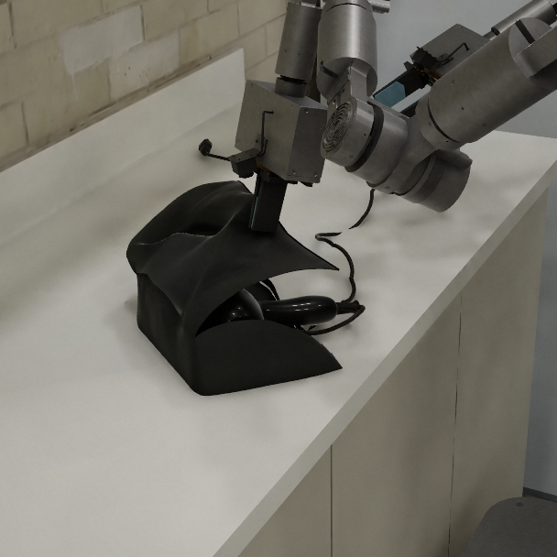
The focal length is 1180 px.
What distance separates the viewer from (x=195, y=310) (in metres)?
1.30

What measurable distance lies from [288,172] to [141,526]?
1.372 ft

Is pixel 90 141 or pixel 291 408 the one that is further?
pixel 90 141

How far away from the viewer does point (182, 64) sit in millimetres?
2077

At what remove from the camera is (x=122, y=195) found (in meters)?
1.84

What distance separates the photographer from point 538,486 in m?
2.58

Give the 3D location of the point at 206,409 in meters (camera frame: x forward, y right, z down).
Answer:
(1.281, -0.078, 0.143)

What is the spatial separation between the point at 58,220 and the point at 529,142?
2.666 feet

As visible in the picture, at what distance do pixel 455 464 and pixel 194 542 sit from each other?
0.85 meters

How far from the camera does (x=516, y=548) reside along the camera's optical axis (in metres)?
1.81

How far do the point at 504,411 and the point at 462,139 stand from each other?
43.11 inches

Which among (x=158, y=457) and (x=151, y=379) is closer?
(x=158, y=457)

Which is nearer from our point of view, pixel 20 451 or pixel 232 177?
pixel 20 451

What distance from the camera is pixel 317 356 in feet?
4.37

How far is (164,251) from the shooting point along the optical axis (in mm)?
1416

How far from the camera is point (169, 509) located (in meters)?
1.12

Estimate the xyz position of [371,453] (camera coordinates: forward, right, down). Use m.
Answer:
(1.486, 0.117, 0.221)

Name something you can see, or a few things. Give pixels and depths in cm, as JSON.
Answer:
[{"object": "black hair dryer power cord", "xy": [347, 256], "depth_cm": 155.5}, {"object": "black bag", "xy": [182, 248], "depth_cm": 141.5}]
